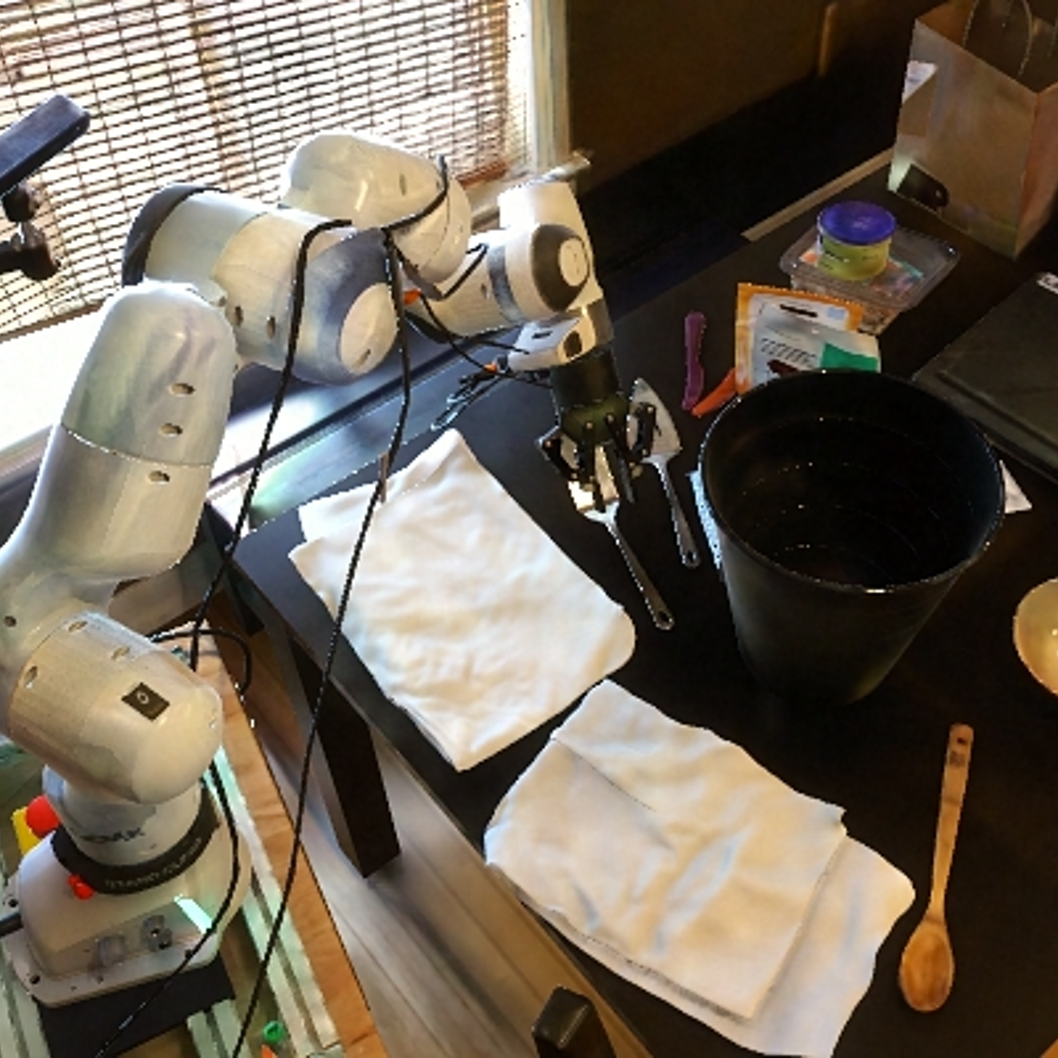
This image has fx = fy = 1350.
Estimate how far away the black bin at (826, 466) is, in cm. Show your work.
Real size ~ 29.7 cm
Edge pixels: (735, 628), (928, 389)
Size in pixels = sqrt((928 - 735)**2 + (628 - 389)**2) = 307 px
Depth = focal length * real size / size in pixels = 1350 * 29.7 / 307 = 130.6 cm
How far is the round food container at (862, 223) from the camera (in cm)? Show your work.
Real size ~ 9.8 cm
Edge pixels: (817, 223), (895, 223)
Size in pixels = 895 - 817 = 78 px
Depth = focal length * real size / size in pixels = 1350 * 9.8 / 78 = 169.6 cm
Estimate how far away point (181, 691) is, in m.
0.94
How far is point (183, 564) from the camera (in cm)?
232.7
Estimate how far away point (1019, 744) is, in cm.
136.4
